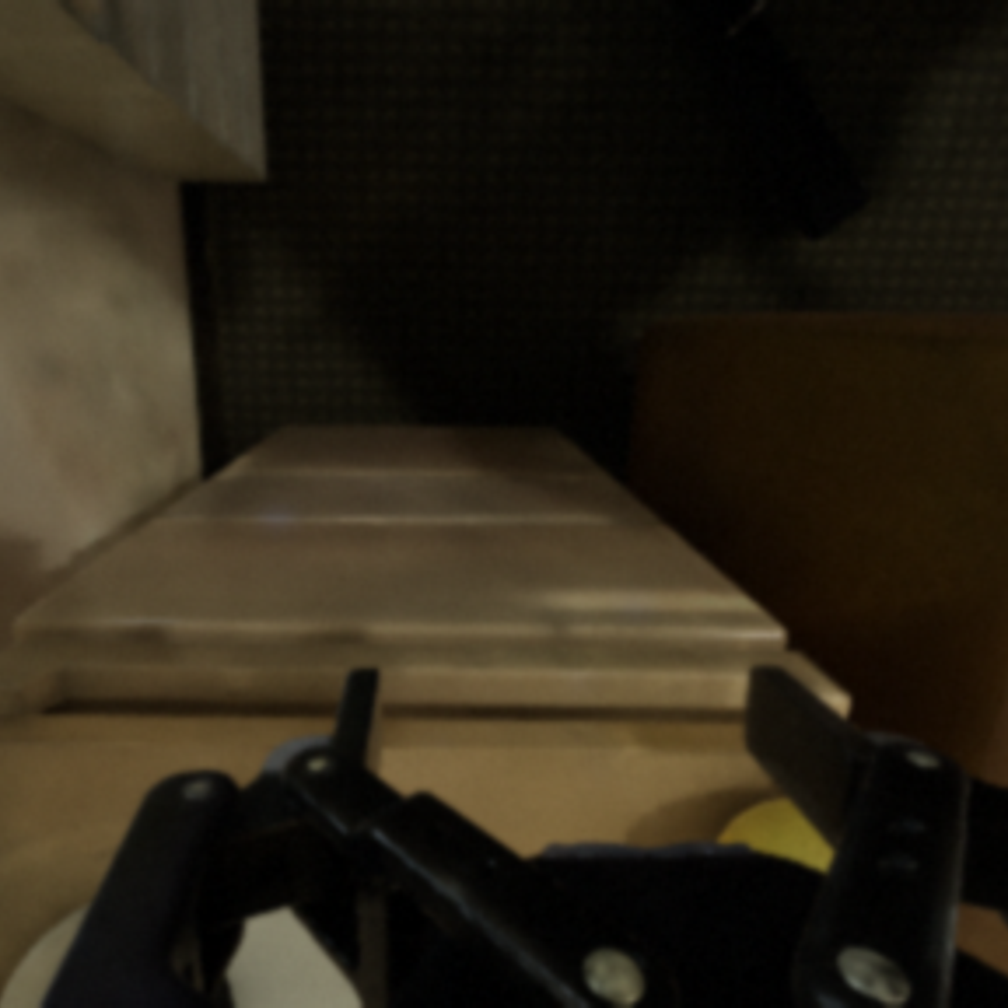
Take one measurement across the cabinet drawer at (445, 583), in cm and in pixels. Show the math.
True span ≈ 37.6 cm
Edges: (70, 578), (738, 588)
Span in the image = √((738 − 70)² + (588 − 578)²) = 668 px
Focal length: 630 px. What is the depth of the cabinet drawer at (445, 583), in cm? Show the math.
Distance from the camera = focal length × true span / span in the image = 630 × 37.6 / 668 = 35.5 cm
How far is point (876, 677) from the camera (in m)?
0.367
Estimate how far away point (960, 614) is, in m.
0.309
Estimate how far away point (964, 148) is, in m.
0.853
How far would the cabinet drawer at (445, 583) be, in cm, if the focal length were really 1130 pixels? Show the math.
Distance from the camera = focal length × true span / span in the image = 1130 × 37.6 / 668 = 63.6 cm
